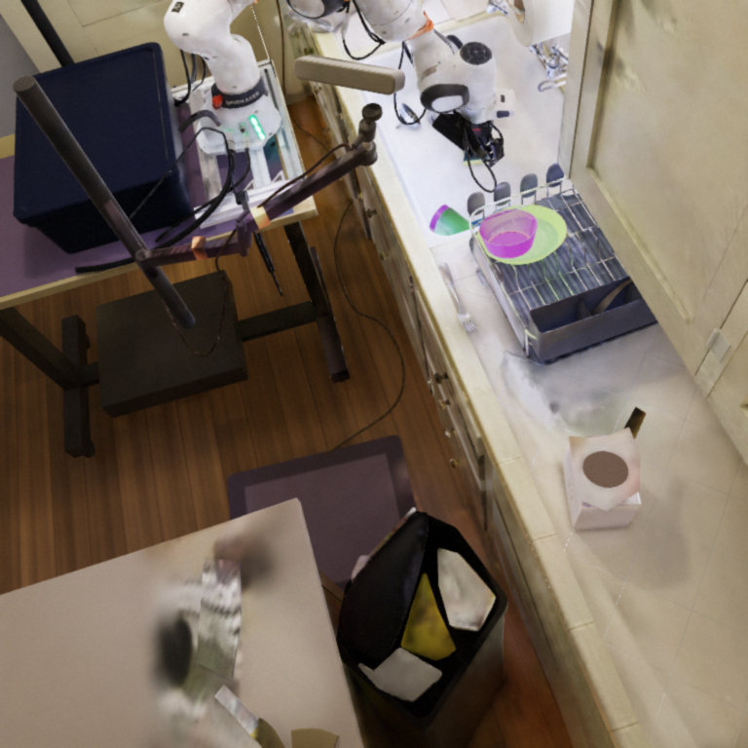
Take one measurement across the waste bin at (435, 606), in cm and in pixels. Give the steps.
Real span ~ 38.4 cm
Edges: (360, 684), (497, 583)
Apparent span = sqrt((497 - 360)**2 + (684 - 583)**2) = 170 px
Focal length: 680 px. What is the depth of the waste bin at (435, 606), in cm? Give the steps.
Distance = focal length * real span / apparent span = 680 * 38.4 / 170 = 153.6 cm
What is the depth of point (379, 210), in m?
1.912
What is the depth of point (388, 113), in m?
2.074
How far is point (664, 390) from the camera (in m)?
1.325
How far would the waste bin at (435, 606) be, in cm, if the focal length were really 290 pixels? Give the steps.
Distance = focal length * real span / apparent span = 290 * 38.4 / 170 = 65.5 cm
